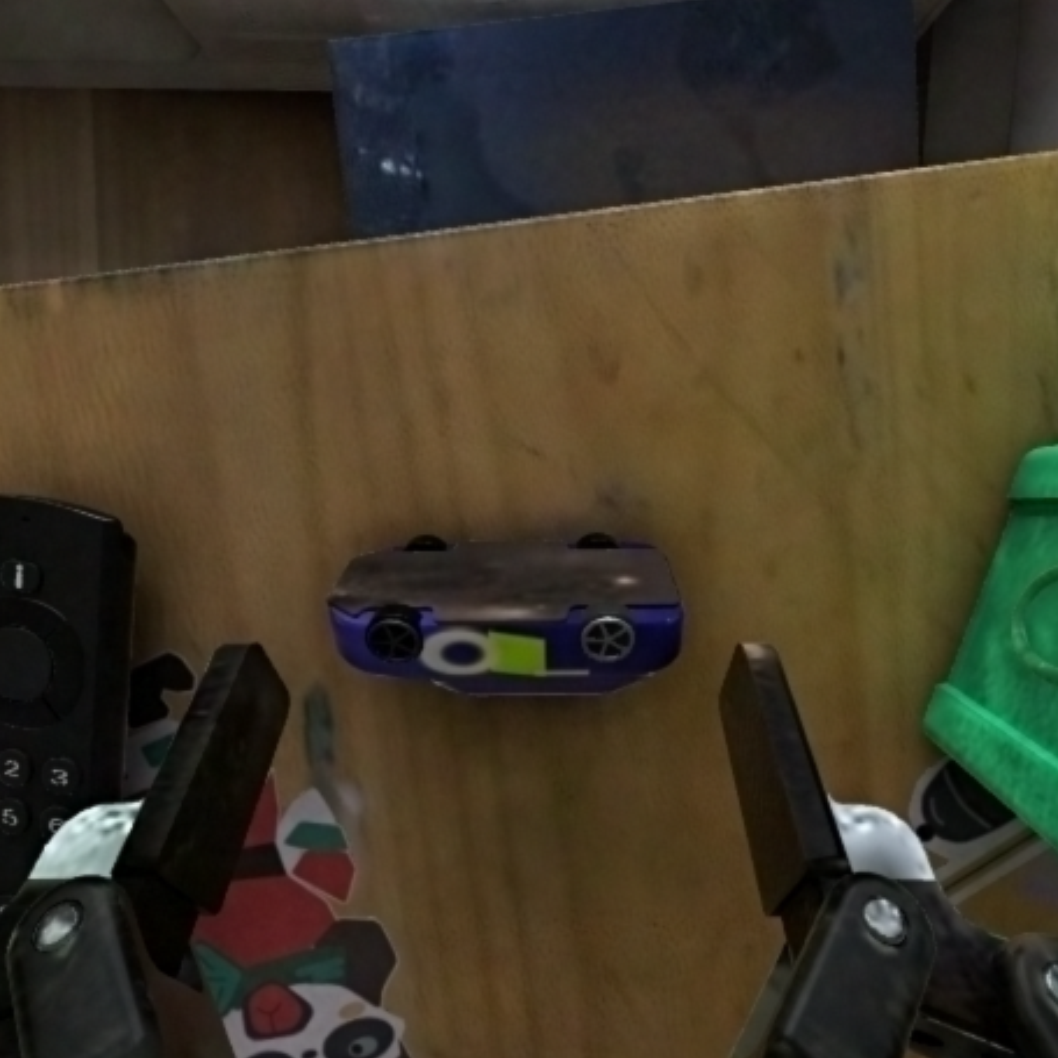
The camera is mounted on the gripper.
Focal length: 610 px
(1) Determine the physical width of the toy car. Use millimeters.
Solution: 33
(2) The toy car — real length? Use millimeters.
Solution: 65
